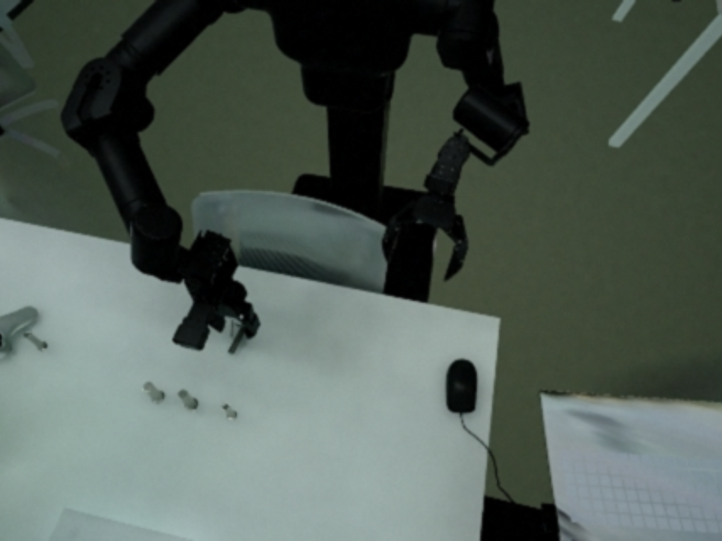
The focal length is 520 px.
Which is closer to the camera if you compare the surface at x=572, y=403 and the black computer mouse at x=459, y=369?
the surface at x=572, y=403

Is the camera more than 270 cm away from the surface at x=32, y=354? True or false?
false

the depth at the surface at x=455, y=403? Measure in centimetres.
104.3 cm

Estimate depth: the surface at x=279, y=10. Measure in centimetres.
90.2 cm

